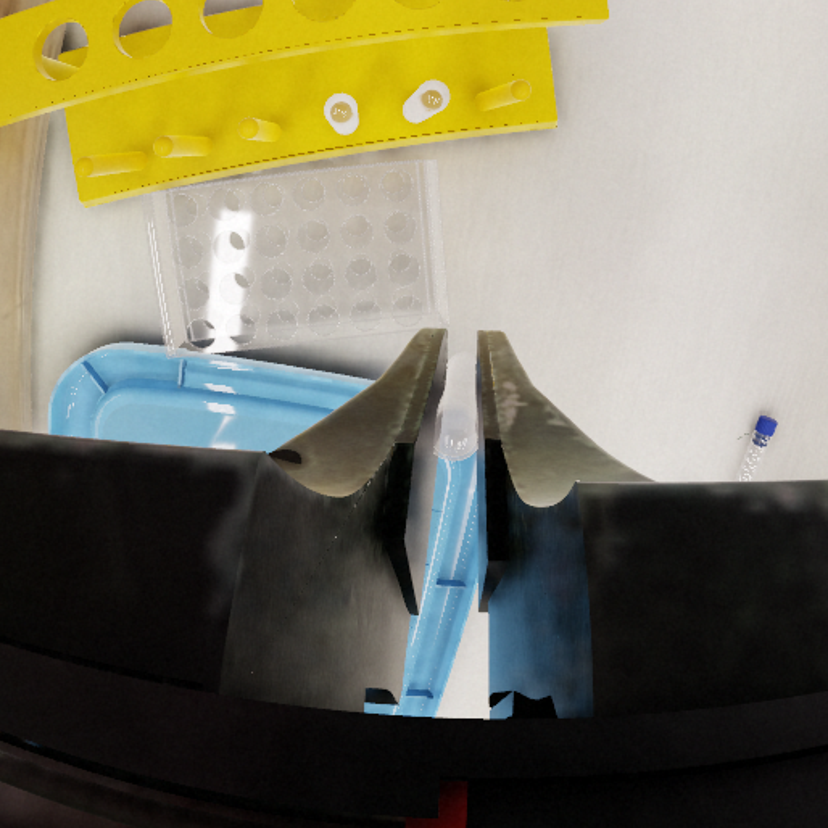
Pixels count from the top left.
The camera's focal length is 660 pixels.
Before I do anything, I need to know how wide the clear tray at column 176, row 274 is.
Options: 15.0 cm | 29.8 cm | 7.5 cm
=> 7.5 cm
